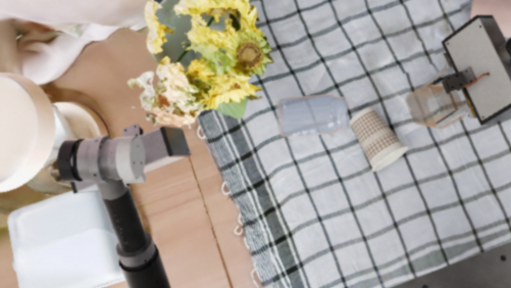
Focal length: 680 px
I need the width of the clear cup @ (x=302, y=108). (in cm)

I'd say 7 cm.

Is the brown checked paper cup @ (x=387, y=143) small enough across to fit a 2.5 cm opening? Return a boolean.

False

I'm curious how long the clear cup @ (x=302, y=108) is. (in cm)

Estimated 13 cm.

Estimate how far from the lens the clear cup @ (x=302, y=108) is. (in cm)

Estimated at 119 cm.

